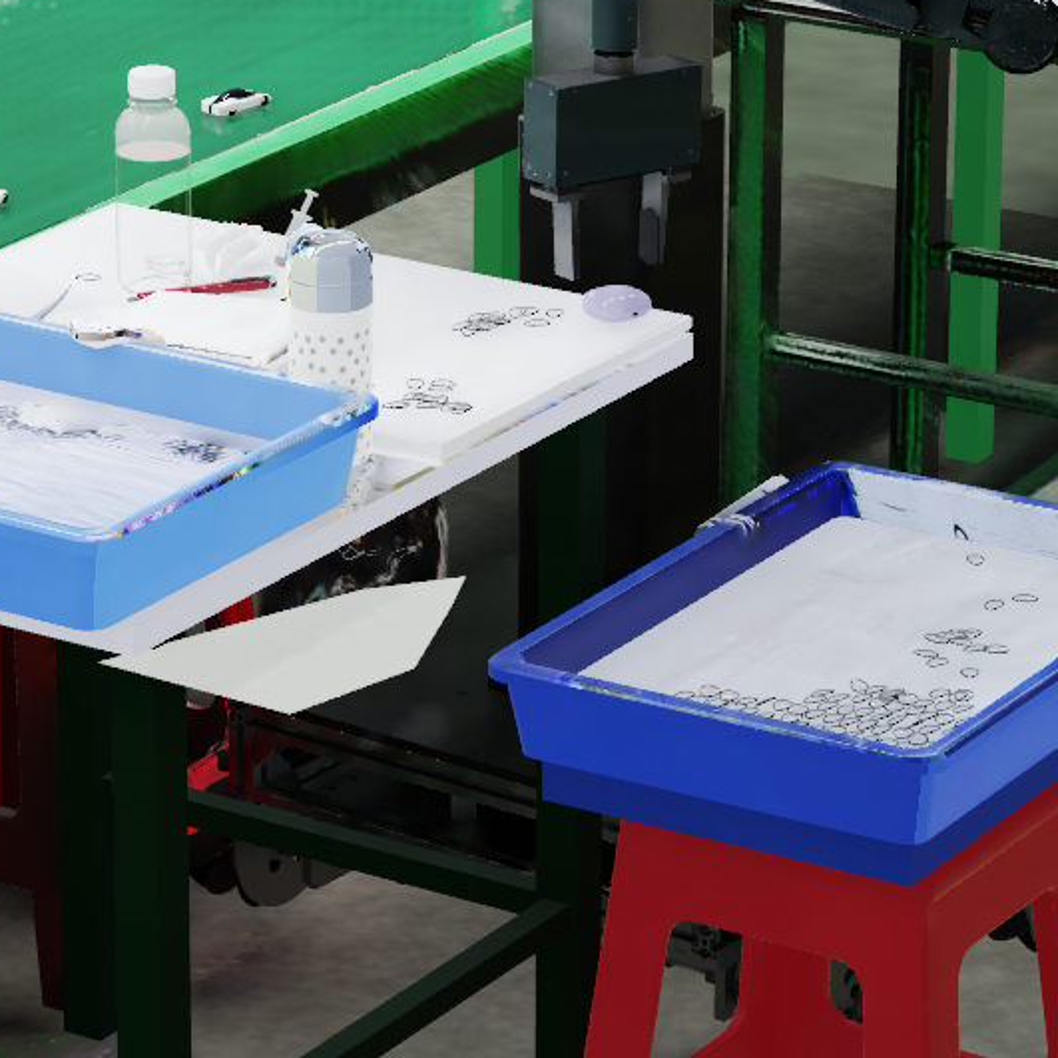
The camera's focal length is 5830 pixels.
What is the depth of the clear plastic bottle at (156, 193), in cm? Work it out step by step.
Physical span: about 6.3 cm
Edges: (115, 194), (191, 193)
Span in pixels = sqrt((191 - 115)^2 + (194 - 193)^2) = 76 px
Depth = focal length * physical span / span in pixels = 5830 * 6.3 / 76 = 483.3 cm
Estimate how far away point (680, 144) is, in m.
4.773
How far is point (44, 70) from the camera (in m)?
5.638
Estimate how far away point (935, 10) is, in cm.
470.6
